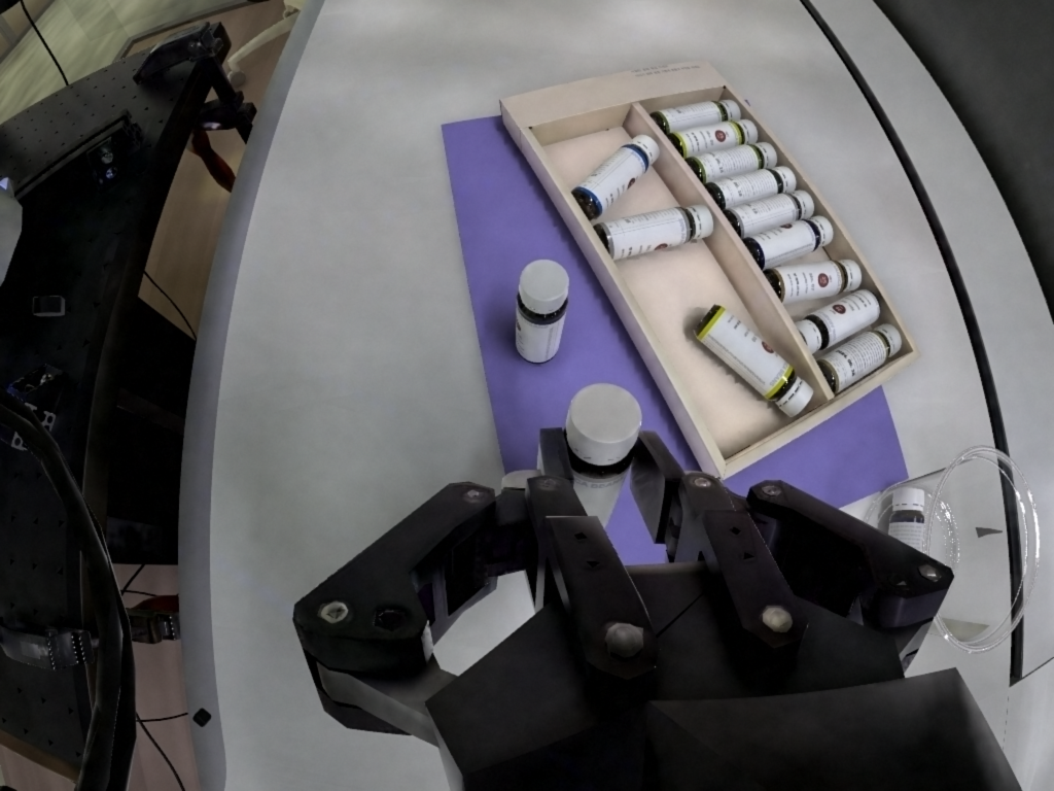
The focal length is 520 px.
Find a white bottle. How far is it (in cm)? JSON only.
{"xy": [538, 336], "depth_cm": 24.9}
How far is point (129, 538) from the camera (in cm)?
57.6
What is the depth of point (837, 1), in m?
0.454
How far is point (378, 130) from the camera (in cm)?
34.5
